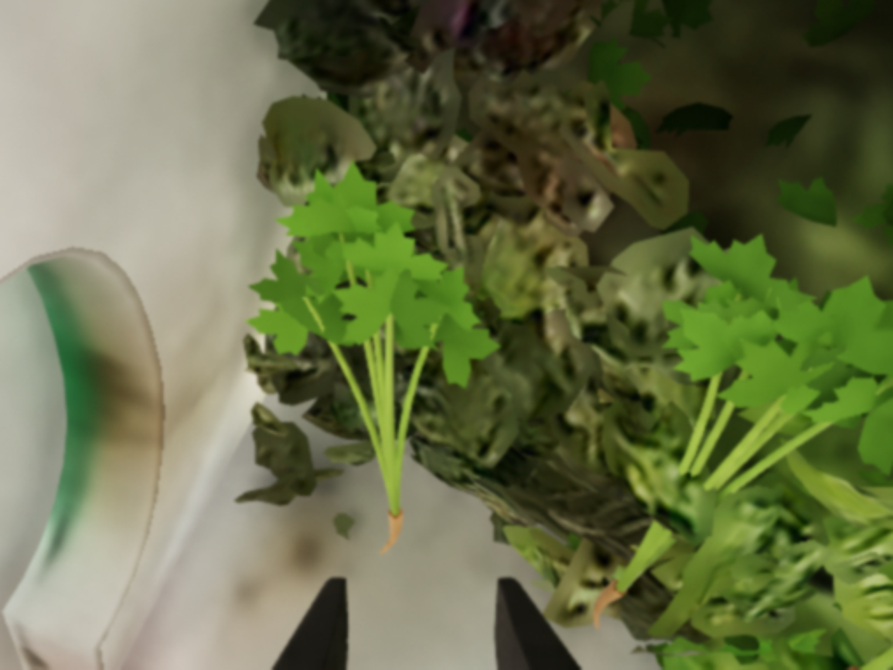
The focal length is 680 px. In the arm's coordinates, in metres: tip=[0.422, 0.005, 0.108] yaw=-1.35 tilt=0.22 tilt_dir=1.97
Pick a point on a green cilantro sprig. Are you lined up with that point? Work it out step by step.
Green cilantro sprig: pixel (333, 220)
Spot straight below the gripper: (470, 395)
Gap right in the picture ≈ -0.024 m
Gap up in the picture ≈ 0.059 m
Picture right, in the arm's axes = (cos(yaw), sin(yaw)) = (cos(-1.35), sin(-1.35)) = (0.219, -0.976)
Picture up, in the arm's axes = (-sin(yaw), cos(yaw)) = (0.976, 0.219)
Move = gap right × picture right + gap up × picture up = -0.024 × (0.219, -0.976) + 0.059 × (0.976, 0.219) = (0.052, 0.036) m
New position = tip + move = (0.422, 0.005) + (0.052, 0.036) = (0.474, 0.041) m
Length of the move = √(0.052² + 0.036²) = 0.063 m
Lined up (within 0.02 m)? 0.063 ≥ 0.02, so no
